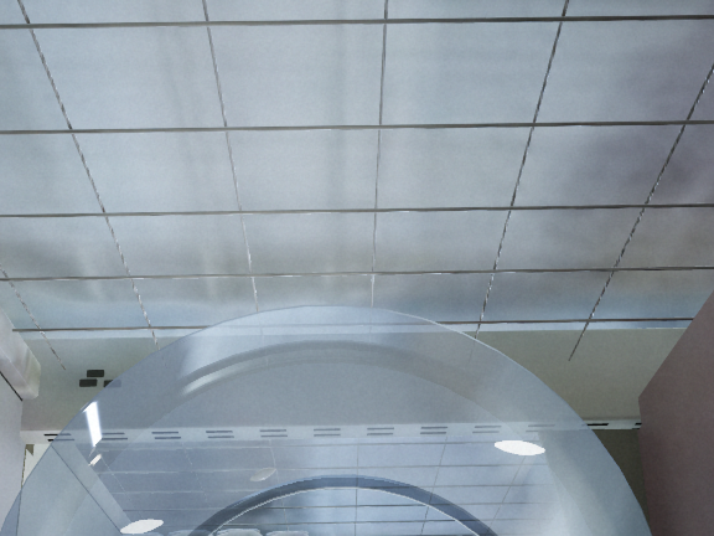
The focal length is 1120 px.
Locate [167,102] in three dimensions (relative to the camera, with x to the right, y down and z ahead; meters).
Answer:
(-0.085, -0.074, 0.503)

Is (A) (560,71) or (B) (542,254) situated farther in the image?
(B) (542,254)

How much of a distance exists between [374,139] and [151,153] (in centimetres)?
10.8

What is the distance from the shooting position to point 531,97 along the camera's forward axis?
1.661ft

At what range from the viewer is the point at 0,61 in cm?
47.3

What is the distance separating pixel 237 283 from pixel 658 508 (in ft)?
0.919

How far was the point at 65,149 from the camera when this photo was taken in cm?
53.6

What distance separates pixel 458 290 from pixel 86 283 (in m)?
0.226

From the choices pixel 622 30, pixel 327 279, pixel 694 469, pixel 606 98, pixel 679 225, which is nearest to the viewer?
pixel 622 30

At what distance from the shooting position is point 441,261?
65.4 cm

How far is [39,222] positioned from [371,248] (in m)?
0.183

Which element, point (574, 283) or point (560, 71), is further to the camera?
point (574, 283)

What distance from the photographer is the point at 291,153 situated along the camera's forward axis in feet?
1.785

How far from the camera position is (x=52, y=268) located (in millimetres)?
651

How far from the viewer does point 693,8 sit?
45.2cm

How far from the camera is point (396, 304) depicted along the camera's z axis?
2.325 feet

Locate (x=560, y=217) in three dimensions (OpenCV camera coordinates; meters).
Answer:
(0.111, -0.027, 0.610)

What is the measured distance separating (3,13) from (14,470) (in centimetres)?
31.9

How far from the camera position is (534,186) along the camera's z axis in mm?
579

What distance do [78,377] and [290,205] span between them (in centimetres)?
20.2

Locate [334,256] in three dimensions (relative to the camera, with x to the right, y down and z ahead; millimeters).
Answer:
(-13, -7, 645)

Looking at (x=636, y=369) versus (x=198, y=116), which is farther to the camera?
(x=636, y=369)

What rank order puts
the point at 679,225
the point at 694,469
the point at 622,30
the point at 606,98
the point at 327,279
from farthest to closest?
the point at 327,279
the point at 679,225
the point at 694,469
the point at 606,98
the point at 622,30
